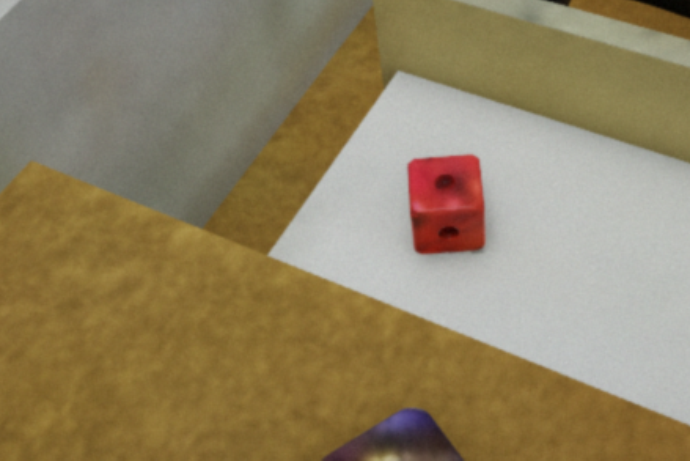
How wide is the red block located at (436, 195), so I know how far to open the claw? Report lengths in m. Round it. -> ~0.03m
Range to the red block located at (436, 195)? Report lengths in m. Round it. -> ~0.50m
